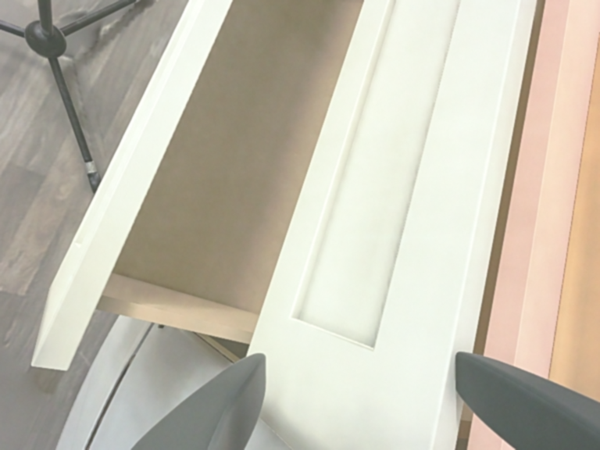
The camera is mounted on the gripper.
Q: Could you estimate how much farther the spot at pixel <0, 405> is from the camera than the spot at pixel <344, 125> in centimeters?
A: about 42.5 centimetres
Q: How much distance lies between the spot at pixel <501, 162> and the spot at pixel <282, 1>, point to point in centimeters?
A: about 60.5 centimetres
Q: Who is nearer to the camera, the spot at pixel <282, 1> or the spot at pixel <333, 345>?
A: the spot at pixel <333, 345>
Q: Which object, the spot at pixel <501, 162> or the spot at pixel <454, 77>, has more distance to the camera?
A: the spot at pixel <454, 77>
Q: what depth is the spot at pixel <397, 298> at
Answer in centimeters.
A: about 17.1 centimetres
